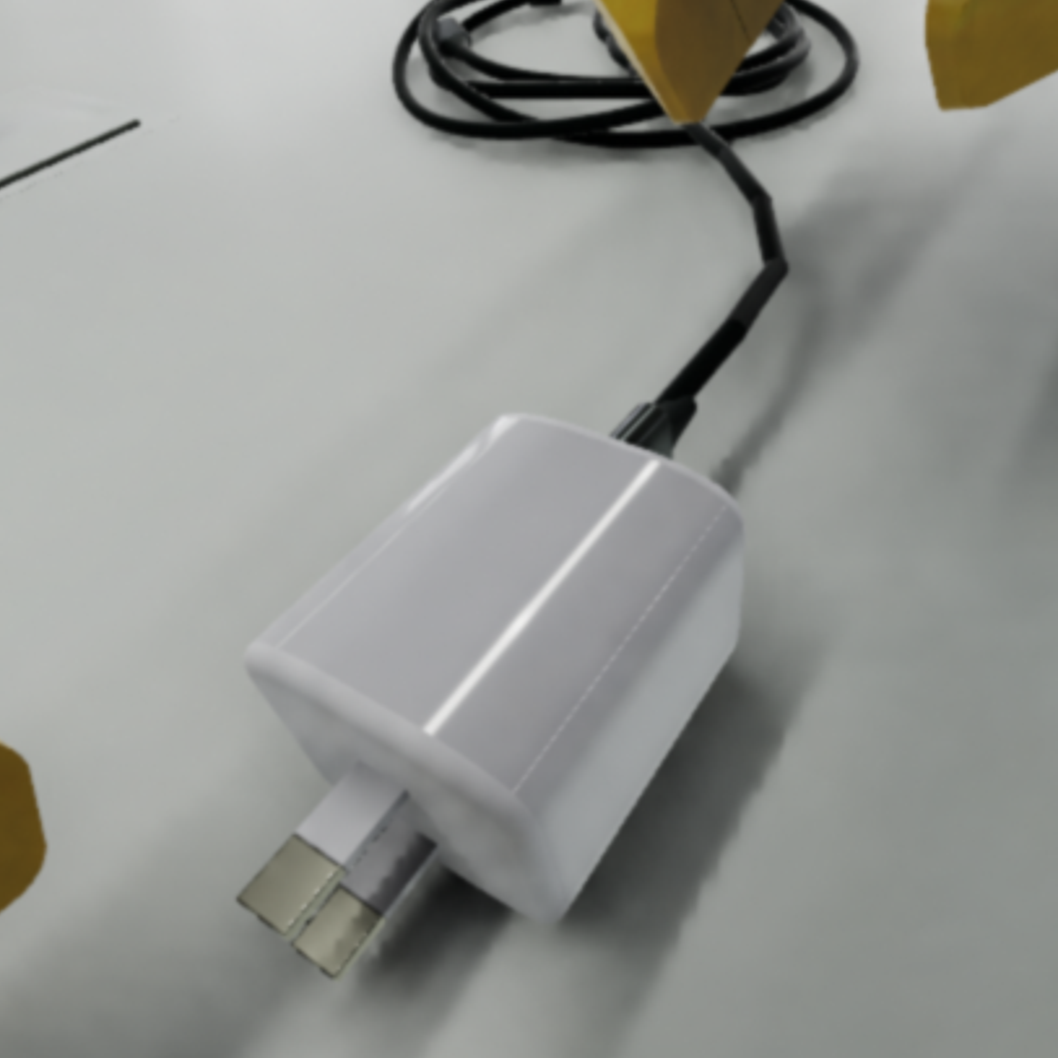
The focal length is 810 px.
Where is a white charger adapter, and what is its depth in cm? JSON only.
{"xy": [591, 622], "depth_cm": 7.5}
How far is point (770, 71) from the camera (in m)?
0.23
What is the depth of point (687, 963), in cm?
8.7
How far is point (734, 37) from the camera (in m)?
0.12
